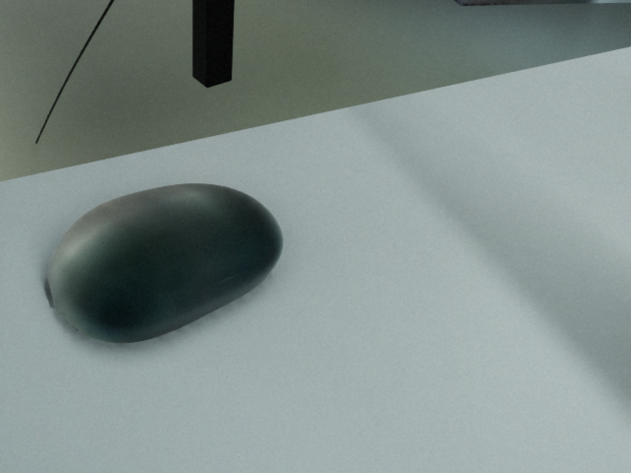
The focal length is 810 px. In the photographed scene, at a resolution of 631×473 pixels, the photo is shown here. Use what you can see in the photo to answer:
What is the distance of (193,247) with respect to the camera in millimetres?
332

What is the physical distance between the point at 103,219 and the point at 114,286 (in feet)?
0.115

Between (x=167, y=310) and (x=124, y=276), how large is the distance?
22mm

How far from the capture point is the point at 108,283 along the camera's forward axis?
0.318 meters

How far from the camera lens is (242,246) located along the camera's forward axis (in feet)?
1.135

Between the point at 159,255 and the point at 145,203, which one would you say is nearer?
the point at 159,255

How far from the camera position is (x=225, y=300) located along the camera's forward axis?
1.157 ft

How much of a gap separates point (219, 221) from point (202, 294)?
3.4cm

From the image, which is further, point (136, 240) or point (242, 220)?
point (242, 220)

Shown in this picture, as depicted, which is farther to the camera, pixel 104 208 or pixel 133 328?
pixel 104 208

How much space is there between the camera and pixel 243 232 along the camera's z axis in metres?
0.350

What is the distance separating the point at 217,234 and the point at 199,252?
14 millimetres

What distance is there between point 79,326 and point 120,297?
32 millimetres

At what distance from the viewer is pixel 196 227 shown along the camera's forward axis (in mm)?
340

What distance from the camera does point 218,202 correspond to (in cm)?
36.0

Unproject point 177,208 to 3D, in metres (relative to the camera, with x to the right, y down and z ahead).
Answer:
(-0.059, -0.012, 0.348)

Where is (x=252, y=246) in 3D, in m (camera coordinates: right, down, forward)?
(-0.027, 0.004, 0.350)

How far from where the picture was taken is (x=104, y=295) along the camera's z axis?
31.9 centimetres

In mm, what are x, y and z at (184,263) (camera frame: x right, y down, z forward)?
(-52, 11, 326)

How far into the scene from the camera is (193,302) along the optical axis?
333mm
